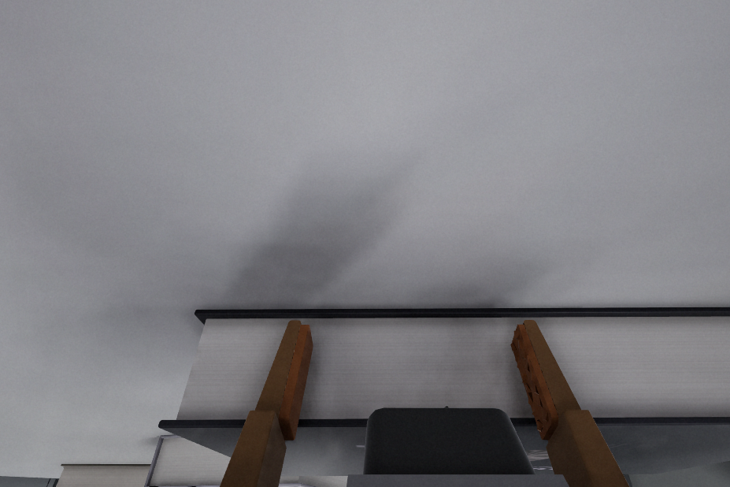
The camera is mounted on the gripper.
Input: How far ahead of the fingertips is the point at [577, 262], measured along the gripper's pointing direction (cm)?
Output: 0.8 centimeters
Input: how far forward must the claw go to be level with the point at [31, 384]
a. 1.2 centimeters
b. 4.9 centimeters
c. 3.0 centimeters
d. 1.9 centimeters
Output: b
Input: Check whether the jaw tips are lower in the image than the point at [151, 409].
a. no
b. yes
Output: a
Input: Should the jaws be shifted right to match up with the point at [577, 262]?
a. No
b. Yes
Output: b
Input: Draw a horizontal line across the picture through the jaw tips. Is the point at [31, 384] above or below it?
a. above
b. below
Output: b
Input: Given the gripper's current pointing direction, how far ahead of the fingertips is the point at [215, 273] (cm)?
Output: 0.9 centimeters
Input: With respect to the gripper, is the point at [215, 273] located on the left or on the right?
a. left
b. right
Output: a
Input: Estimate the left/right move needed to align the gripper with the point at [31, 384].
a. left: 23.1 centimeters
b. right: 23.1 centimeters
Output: a
